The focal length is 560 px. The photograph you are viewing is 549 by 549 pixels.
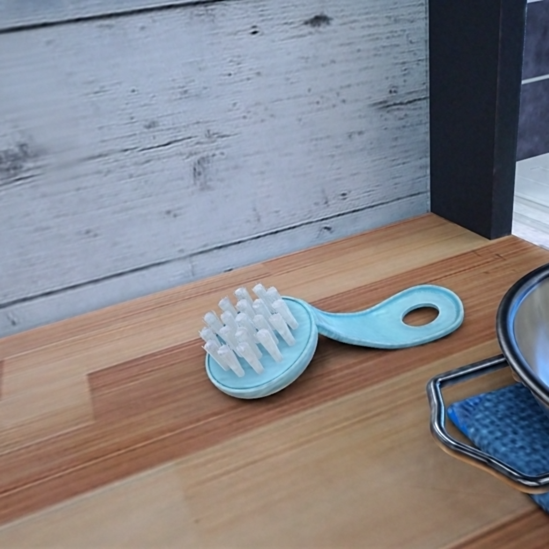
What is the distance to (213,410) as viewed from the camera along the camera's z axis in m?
0.184

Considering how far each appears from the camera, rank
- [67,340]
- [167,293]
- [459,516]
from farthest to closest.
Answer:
[167,293]
[67,340]
[459,516]

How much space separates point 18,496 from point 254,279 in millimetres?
135

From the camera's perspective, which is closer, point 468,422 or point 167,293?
point 468,422

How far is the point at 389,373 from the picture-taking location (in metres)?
0.188

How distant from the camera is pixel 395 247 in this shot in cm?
27.3

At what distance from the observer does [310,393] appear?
0.185 metres

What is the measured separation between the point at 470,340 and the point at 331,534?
9.3 centimetres

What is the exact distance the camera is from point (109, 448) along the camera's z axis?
0.571 feet

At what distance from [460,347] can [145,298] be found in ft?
0.465

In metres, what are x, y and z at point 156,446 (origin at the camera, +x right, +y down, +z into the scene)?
(-0.036, 0.053, 0.172)

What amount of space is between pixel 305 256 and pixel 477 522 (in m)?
0.162

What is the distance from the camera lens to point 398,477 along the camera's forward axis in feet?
0.489

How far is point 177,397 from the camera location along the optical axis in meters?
0.192

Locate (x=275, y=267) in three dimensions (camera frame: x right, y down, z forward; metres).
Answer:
(0.000, -0.004, 0.271)

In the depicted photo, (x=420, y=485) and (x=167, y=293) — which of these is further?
(x=167, y=293)

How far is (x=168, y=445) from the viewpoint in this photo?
0.172 m
